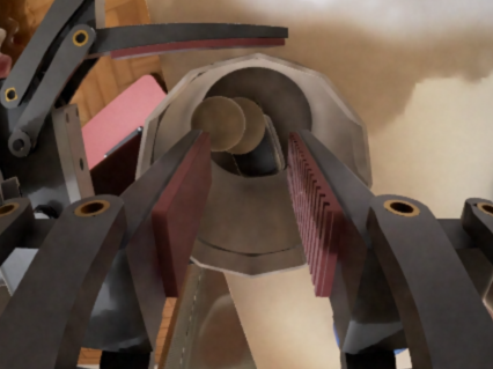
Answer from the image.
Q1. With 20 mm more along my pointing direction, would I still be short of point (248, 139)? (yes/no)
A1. yes

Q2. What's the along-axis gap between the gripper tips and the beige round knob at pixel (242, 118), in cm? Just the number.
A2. 2.5

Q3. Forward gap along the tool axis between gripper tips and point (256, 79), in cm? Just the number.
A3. 6.5

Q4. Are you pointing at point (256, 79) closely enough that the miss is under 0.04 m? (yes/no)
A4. yes

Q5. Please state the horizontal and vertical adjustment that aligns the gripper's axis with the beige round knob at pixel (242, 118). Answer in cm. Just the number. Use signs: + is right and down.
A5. -0.3, -1.1

